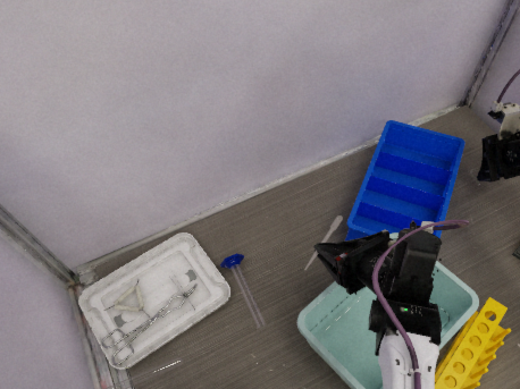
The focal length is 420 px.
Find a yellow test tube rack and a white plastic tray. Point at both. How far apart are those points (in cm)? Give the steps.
Yellow test tube rack: at (454, 373), depth ≈ 76.2 cm
White plastic tray: at (204, 302), depth ≈ 93.1 cm
Gap across the image ≈ 49.3 cm
Depth gap = 93.1 − 76.2 = 16.9 cm
Total distance = √(gap across the image² + depth gap²) = √(49.3² + 16.9²) = 52.1 cm
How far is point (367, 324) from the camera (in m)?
0.90
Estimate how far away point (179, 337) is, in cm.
90.6
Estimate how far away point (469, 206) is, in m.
1.04
